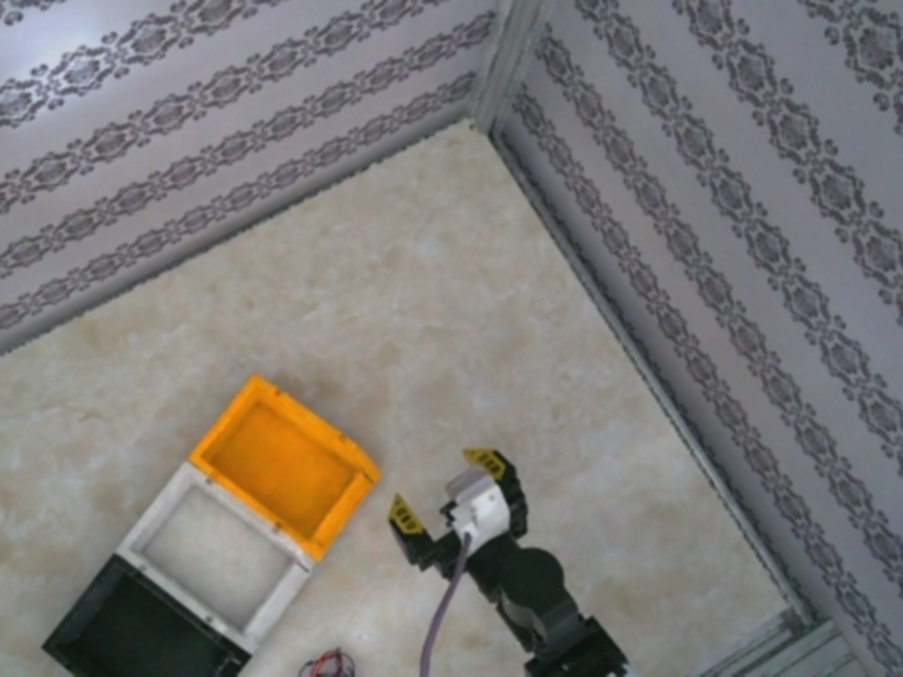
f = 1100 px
End to end, the white bin located at [194, 565] spans about 0.19 m.
The width of the white bin located at [194, 565] is 0.12 m.
Width-wise, the orange bin located at [311, 492] comes in at 0.12 m.
The orange bin located at [311, 492] is at a depth of 1.26 m.
The estimated distance from the orange bin located at [311, 492] to the white bin located at [194, 565] is 0.15 m.
